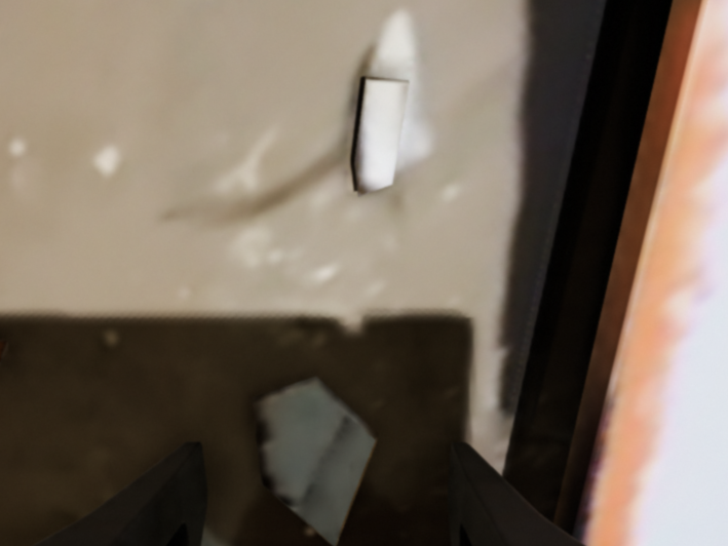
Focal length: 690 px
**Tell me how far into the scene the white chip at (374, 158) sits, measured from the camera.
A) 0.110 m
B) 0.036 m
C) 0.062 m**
A) 0.110 m

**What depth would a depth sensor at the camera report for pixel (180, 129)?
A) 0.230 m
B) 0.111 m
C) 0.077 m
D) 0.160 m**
B) 0.111 m

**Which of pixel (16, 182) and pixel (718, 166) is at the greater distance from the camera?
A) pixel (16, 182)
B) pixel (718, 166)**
A) pixel (16, 182)

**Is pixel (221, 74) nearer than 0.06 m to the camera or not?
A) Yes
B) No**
B) No

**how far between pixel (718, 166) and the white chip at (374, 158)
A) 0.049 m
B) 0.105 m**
A) 0.049 m

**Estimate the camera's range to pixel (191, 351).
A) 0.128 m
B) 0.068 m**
A) 0.128 m

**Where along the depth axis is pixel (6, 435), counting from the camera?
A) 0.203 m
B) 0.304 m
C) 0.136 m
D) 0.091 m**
C) 0.136 m

